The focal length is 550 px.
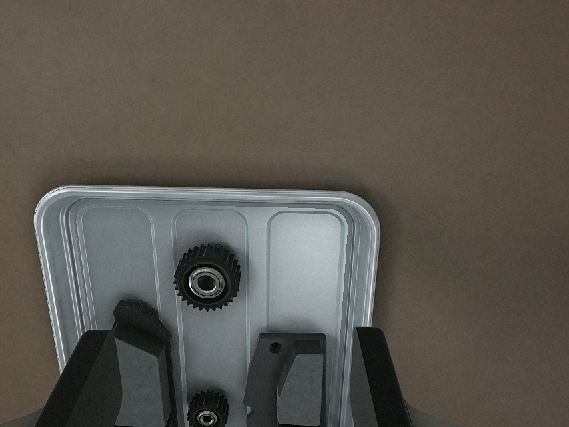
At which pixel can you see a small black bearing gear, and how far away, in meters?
(202, 404), 0.269 meters

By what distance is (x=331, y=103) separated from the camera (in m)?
0.221

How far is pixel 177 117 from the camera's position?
224 mm

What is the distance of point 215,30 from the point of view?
0.210m

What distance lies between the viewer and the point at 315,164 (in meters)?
0.231

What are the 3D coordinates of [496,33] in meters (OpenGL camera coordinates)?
(0.080, 0.068, -0.209)

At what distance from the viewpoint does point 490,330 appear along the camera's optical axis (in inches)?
10.31

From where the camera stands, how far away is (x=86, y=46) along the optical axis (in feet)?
0.701

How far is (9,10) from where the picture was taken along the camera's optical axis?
0.686 feet

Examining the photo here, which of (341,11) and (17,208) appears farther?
(17,208)

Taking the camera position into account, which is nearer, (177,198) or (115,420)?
(115,420)

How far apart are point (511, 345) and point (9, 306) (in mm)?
240

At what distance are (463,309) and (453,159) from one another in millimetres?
73

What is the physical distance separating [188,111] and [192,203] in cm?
3.9

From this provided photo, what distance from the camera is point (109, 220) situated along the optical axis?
0.795 feet

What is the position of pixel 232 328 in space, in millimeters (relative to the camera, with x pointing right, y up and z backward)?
(-25, -55, -264)

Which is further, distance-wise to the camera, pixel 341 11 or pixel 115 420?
pixel 341 11

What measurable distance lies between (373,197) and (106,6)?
0.130 metres

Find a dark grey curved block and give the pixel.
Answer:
(298,390)
